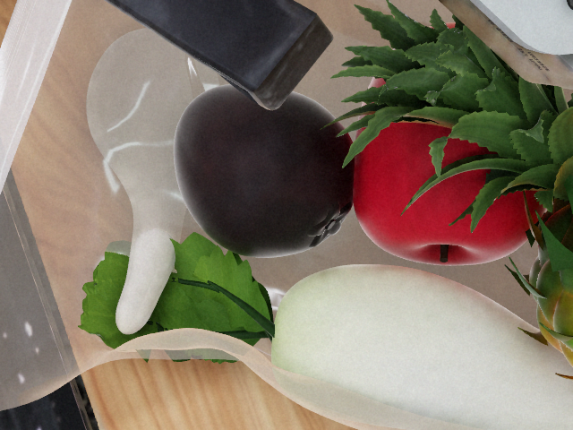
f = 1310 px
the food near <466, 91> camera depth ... 15 inches
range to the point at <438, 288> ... 16 inches
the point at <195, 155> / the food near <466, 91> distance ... 4 inches
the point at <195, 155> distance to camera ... 16 inches
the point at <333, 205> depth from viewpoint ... 16 inches
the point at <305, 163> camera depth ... 16 inches
